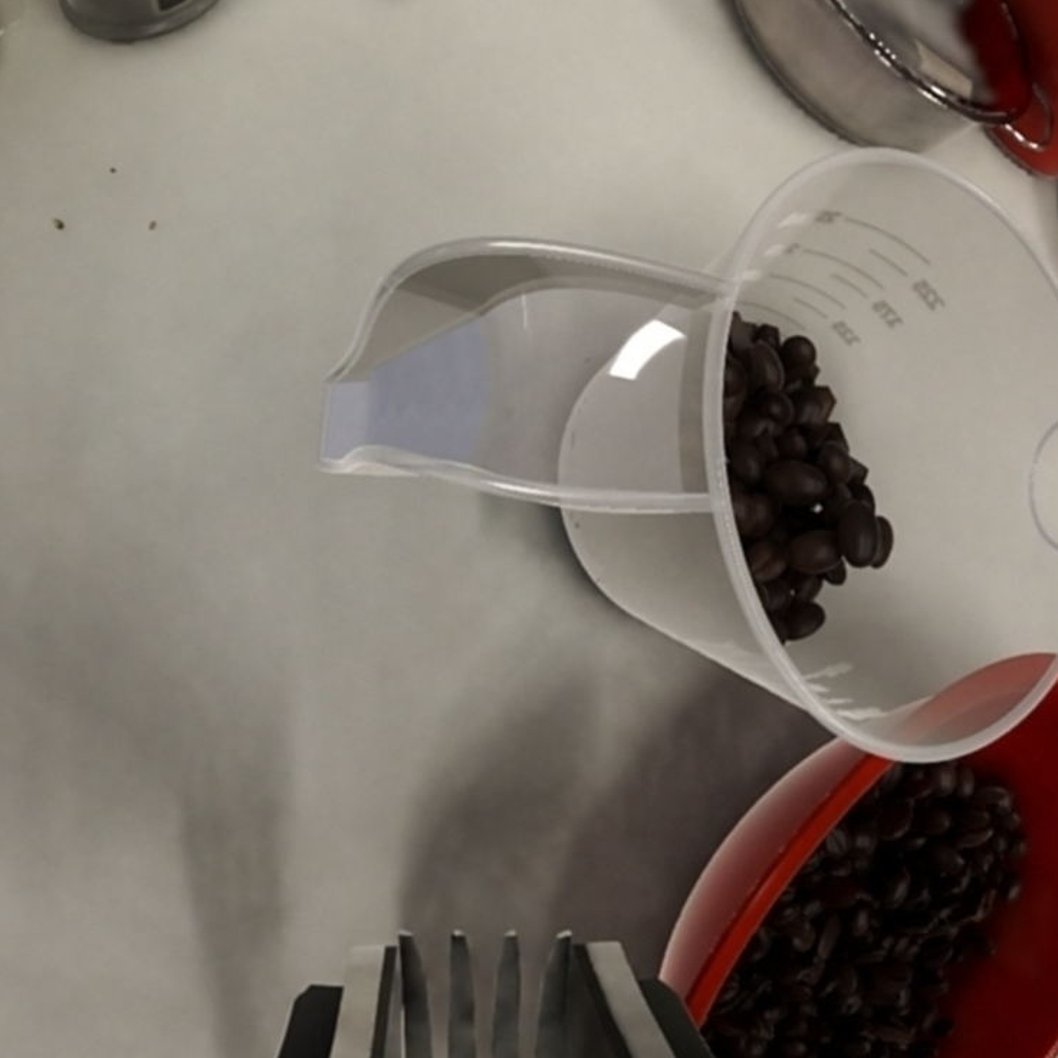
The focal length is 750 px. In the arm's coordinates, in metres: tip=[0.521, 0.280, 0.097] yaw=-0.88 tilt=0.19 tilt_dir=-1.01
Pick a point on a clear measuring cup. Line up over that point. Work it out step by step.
Clear measuring cup: pixel (936, 519)
Going straight down, the gripper lands at: (420, 833)
Error right in the image ≈ 0.096 m
Error up in the image ≈ 0.067 m
Image right, in the arm's axes = (cos(yaw), sin(yaw)) = (cos(-0.88), sin(-0.88)) = (0.637, -0.771)
Image up, in the arm's axes = (-sin(yaw), cos(yaw)) = (0.771, 0.637)
Move = error right × image right + error up × image up = 0.096 × (0.637, -0.771) + 0.067 × (0.771, 0.637) = (0.113, -0.031) m
Goal = tip + move = (0.521, 0.280) + (0.113, -0.031) = (0.634, 0.249) m
Length of the move = √(0.113² + (-0.031)²) = 0.117 m
Lined up before moving (within 0.02 m)? 0.117 ≥ 0.02, so no
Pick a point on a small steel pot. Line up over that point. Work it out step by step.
Small steel pot: pixel (864, 109)
Going straight down, the gripper lands at: (420, 833)
Error right in the image ≈ 0.116 m
Error up in the image ≈ 0.180 m
Image right, in the arm's axes = (cos(yaw), sin(yaw)) = (cos(-0.88), sin(-0.88)) = (0.637, -0.771)
Image up, in the arm's axes = (-sin(yaw), cos(yaw)) = (0.771, 0.637)
Move = error right × image right + error up × image up = 0.116 × (0.637, -0.771) + 0.180 × (0.771, 0.637) = (0.213, 0.025) m
Goal = tip + move = (0.521, 0.280) + (0.213, 0.025) = (0.734, 0.305) m
Length of the move = √(0.213² + 0.025²) = 0.214 m
Lined up before moving (within 0.02 m)? 0.214 ≥ 0.02, so no
